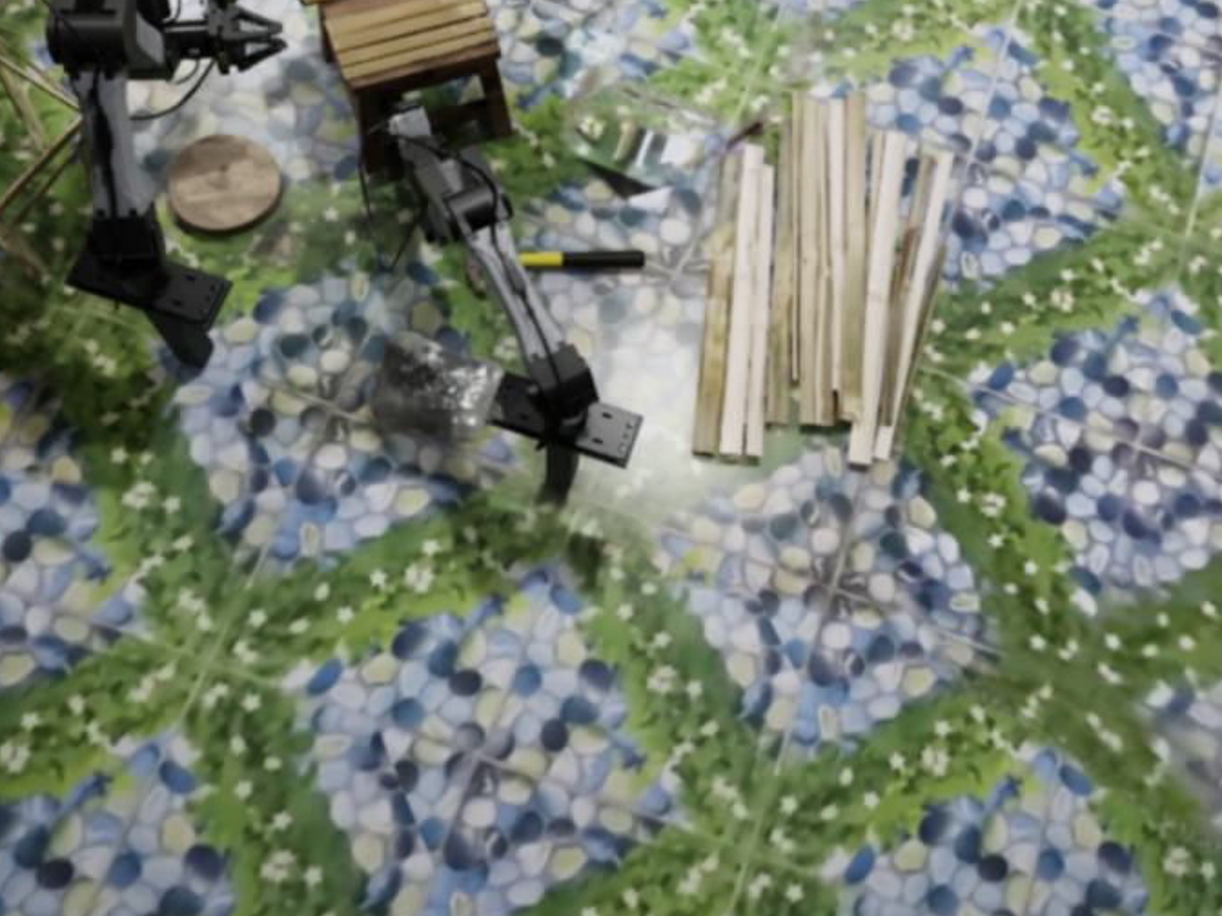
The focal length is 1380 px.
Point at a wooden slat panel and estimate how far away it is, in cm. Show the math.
Position in the image: (368, 22)
Edge pixels: (335, 51), (489, 12)
Apparent span = sqrt((489 - 335)**2 + (51 - 12)**2) = 159 px
Real span ~ 25.0 cm
Distance = focal length * real span / apparent span = 1380 * 25.0 / 159 = 217.0 cm
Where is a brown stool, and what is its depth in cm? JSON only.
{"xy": [481, 57], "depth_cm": 221.2}
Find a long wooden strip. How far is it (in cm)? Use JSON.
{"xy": [743, 261], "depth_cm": 240.7}
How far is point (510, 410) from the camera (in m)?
1.955
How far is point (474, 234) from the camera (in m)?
1.855
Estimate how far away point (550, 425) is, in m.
1.894
